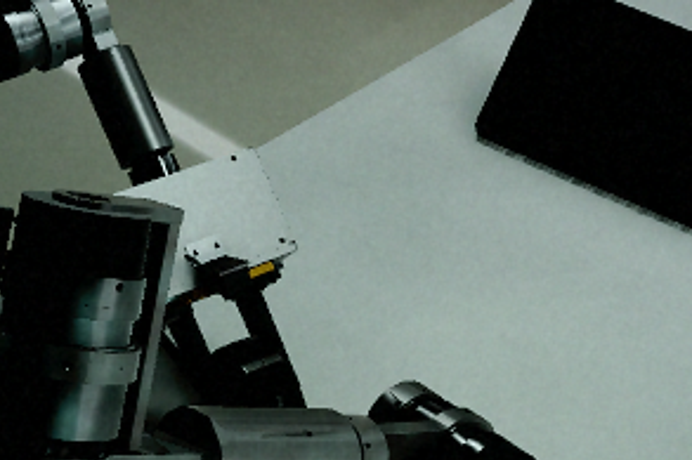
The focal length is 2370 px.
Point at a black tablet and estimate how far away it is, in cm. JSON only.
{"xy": [688, 95], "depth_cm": 197.6}
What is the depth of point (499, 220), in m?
1.955
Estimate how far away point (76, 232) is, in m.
1.029
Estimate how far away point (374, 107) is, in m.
2.062
